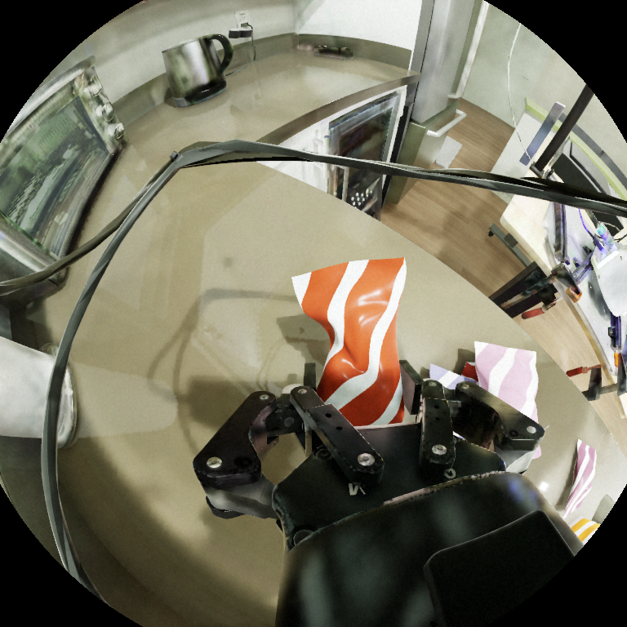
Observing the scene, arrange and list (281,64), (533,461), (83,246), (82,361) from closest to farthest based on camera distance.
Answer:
1. (83,246)
2. (533,461)
3. (82,361)
4. (281,64)

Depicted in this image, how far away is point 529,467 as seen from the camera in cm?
17.6

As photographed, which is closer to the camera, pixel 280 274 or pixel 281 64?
pixel 280 274

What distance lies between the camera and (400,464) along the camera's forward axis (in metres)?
0.068

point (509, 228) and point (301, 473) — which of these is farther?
point (509, 228)

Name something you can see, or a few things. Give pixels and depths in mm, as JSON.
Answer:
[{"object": "electric kettle", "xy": [188, 70], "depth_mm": 356}]

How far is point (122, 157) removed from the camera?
0.396 metres

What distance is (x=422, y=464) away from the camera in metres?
0.064

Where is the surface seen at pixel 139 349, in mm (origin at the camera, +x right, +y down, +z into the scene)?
(-205, 42, 237)

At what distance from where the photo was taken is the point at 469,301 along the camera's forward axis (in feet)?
0.817

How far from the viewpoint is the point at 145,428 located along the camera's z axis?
0.678ft

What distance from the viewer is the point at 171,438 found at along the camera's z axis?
0.204m

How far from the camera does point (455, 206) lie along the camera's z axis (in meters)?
1.473

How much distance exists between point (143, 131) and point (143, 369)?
675 mm

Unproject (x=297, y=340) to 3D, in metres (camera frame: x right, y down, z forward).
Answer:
(-0.016, 0.027, 0.239)

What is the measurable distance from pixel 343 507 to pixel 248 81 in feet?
3.076

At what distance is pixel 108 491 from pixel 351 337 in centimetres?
35.4

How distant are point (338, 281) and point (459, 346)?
17.2 cm
